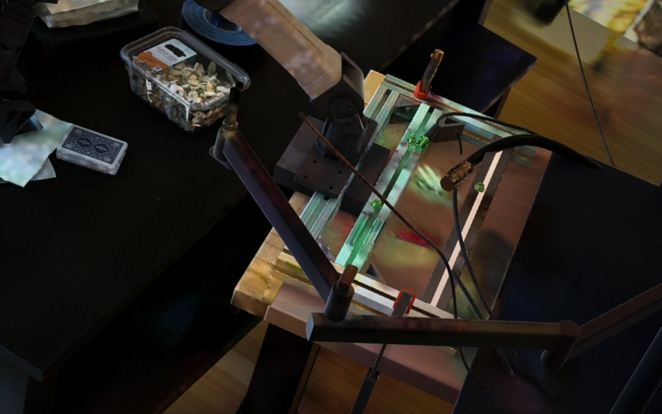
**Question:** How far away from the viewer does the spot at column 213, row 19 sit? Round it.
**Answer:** 2.2 m

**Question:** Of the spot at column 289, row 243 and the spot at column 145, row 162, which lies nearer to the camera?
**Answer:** the spot at column 289, row 243

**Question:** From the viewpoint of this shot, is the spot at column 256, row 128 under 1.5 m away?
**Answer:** nope

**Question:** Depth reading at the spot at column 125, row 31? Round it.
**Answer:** 2.2 m

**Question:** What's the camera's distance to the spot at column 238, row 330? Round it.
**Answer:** 2.2 m

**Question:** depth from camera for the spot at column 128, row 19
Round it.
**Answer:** 2.2 m

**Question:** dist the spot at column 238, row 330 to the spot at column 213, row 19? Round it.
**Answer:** 0.5 m

